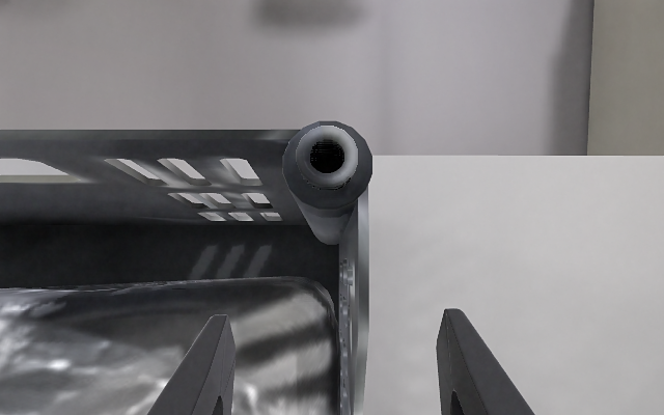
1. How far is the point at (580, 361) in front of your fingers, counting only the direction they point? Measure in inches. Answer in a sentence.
Along where the gripper points, the separation between its tips and the point at (580, 361) is 3.4 in.
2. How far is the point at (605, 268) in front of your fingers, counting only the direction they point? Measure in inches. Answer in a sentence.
Along where the gripper points, the separation between its tips and the point at (605, 268) is 4.9 in.
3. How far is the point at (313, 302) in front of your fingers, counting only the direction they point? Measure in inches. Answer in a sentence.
Along where the gripper points, the separation between its tips and the point at (313, 302) is 1.6 in.
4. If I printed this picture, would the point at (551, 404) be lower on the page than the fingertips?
Yes.
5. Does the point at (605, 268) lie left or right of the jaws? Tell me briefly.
The point at (605, 268) is positioned to the gripper's right.
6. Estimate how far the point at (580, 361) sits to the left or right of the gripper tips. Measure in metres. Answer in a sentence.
To line the gripper up with the point at (580, 361), it needs to move 0.133 m to the right.
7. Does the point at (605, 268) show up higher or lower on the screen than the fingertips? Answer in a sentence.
The point at (605, 268) is higher in the photo.
